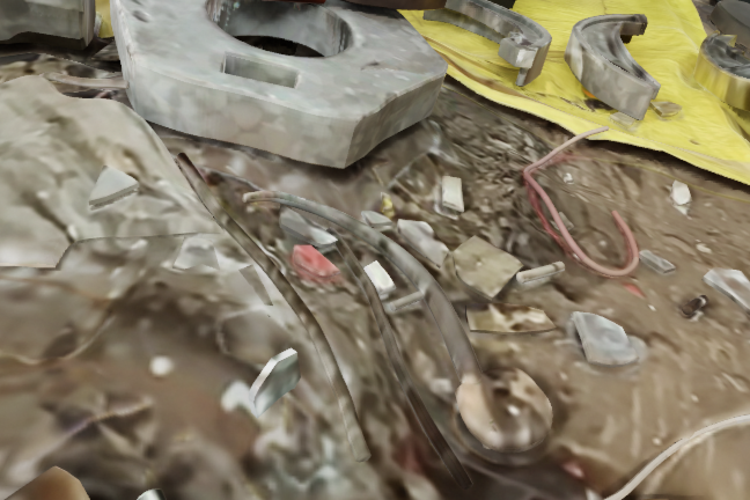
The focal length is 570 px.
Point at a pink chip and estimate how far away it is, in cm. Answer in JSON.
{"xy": [320, 264], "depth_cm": 23.2}
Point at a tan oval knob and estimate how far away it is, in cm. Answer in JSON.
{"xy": [521, 410], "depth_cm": 19.9}
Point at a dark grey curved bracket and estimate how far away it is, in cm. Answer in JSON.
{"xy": [498, 27], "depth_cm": 43.4}
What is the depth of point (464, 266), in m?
0.255
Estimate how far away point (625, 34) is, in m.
0.485
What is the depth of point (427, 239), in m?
0.264
